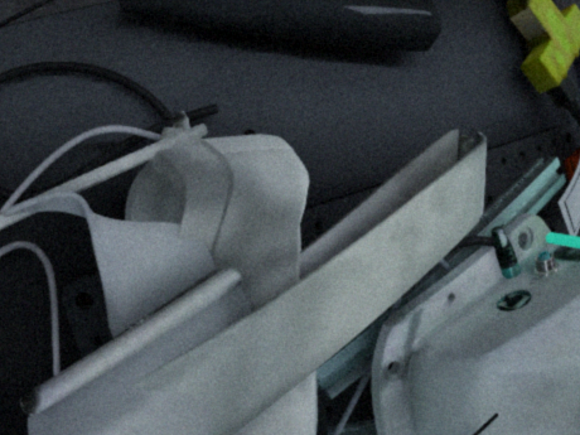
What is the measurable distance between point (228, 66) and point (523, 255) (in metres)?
0.239

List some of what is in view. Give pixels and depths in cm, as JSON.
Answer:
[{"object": "white curved equipment", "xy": [208, 401], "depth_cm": 18.0}, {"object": "yellow power outlet splitter", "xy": [545, 24], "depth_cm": 36.1}]

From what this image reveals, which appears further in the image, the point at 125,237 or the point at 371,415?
the point at 371,415

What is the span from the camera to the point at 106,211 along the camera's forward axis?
0.891 feet

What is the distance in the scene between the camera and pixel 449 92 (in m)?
0.362

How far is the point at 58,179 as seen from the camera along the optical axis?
26.0 cm

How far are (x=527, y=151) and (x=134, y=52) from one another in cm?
32.5

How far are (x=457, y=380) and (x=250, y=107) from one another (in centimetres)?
20.7

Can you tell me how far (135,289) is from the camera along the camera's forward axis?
182 millimetres

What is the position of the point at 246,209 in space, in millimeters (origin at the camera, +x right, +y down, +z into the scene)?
(-18, -3, 194)

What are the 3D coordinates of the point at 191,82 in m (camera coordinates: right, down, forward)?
(-0.062, -0.084, 0.287)

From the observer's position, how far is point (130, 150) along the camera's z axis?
0.275 meters

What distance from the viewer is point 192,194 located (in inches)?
7.53

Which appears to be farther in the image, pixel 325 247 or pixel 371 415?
pixel 371 415

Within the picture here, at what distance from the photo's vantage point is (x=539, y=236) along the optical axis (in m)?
0.317

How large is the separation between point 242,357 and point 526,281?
0.654ft

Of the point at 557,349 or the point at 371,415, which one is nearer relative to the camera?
the point at 557,349

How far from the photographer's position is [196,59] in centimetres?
28.8
